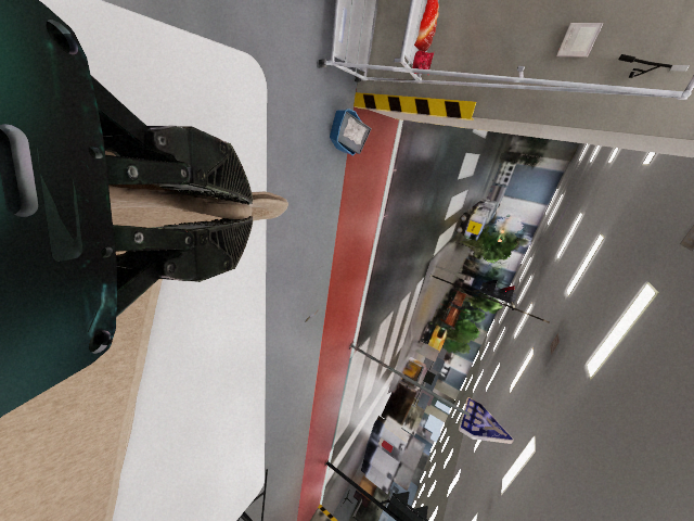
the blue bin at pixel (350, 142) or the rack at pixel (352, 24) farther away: blue bin
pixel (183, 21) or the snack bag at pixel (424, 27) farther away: snack bag at pixel (424, 27)
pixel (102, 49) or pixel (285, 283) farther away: pixel (285, 283)
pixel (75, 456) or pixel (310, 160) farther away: pixel (310, 160)
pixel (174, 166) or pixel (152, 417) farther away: pixel (152, 417)
